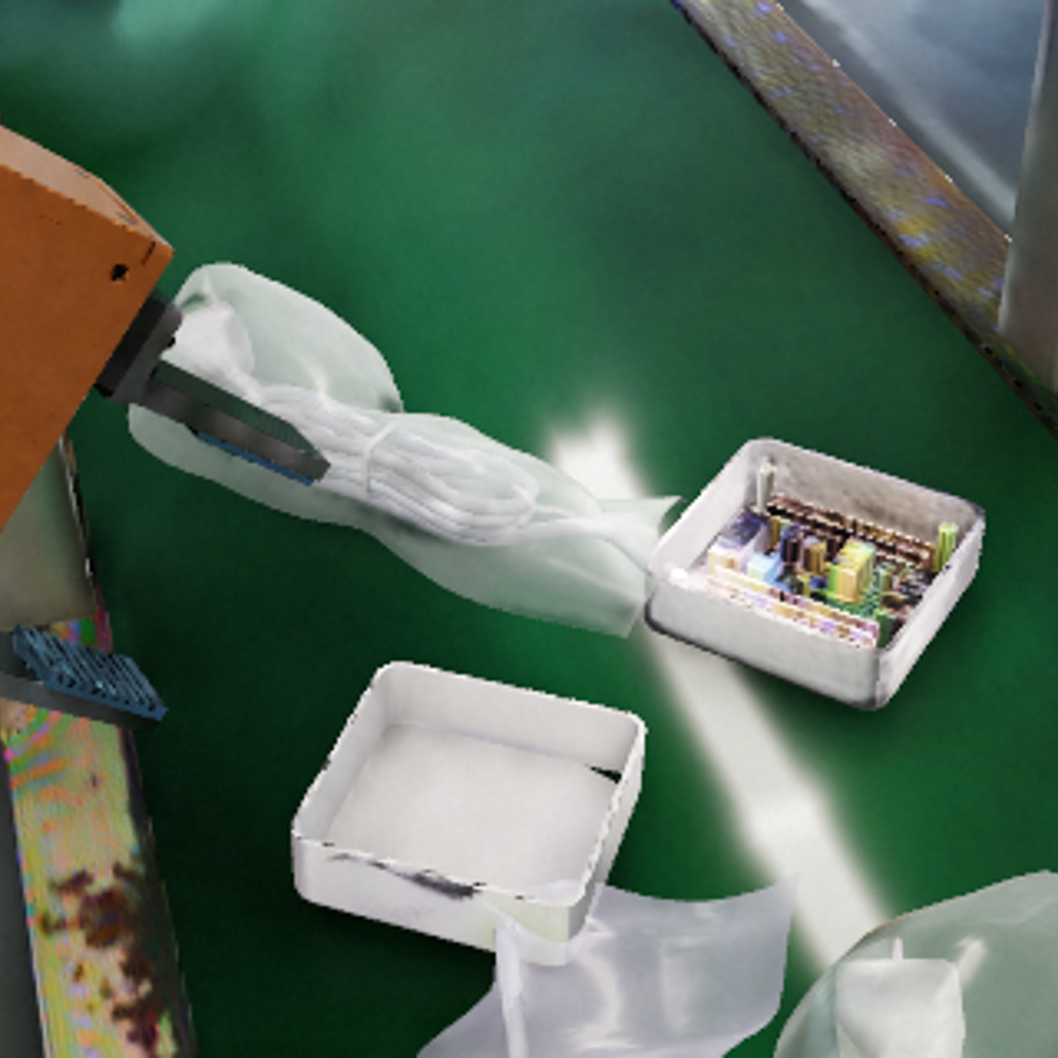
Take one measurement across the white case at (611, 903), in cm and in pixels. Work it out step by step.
Real size ≈ 15.4 cm
Edge pixels: (291, 832), (786, 942)
Size in the image = √((786 − 291)² + (942 − 832)²) = 507 px
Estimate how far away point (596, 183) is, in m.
0.97
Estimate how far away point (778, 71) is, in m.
1.02
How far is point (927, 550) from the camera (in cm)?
71.8
